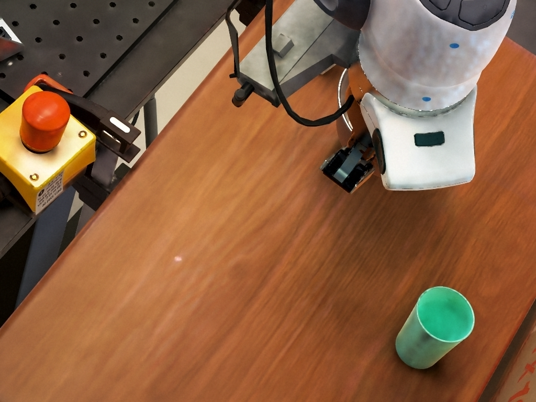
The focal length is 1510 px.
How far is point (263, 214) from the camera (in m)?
1.275
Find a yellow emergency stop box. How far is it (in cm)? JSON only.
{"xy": [50, 135], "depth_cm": 116.1}
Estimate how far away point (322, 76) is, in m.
1.365
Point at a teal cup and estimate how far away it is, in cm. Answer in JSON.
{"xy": [436, 319], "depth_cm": 124.0}
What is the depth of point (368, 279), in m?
1.270
